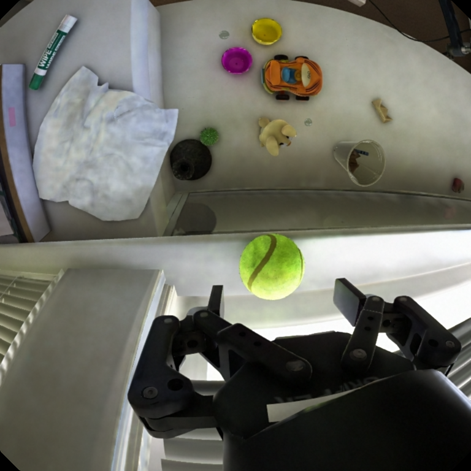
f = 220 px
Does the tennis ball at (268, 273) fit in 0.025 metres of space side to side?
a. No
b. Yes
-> a. No
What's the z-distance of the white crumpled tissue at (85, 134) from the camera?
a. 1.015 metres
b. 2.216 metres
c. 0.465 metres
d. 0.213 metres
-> d. 0.213 metres
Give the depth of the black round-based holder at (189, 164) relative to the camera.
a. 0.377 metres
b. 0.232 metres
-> a. 0.377 metres
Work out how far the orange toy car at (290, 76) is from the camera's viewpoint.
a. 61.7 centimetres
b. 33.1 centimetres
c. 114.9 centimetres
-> b. 33.1 centimetres
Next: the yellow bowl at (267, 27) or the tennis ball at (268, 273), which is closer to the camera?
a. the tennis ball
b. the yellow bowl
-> a. the tennis ball
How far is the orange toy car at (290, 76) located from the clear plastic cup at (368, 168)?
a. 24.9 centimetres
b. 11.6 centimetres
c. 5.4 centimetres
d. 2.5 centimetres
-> a. 24.9 centimetres
